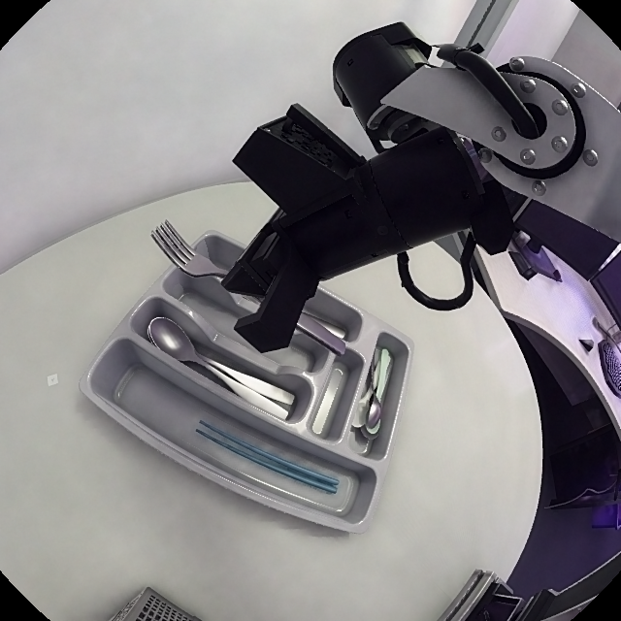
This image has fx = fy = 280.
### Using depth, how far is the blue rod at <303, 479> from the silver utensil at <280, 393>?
around 112 mm

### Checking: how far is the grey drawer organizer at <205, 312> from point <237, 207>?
around 253 mm

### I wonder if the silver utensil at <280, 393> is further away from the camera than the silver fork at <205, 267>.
yes

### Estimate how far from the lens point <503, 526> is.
around 299 mm

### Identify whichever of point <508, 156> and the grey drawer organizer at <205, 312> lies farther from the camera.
the grey drawer organizer at <205, 312>

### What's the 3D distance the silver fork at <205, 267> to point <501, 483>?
around 563 mm

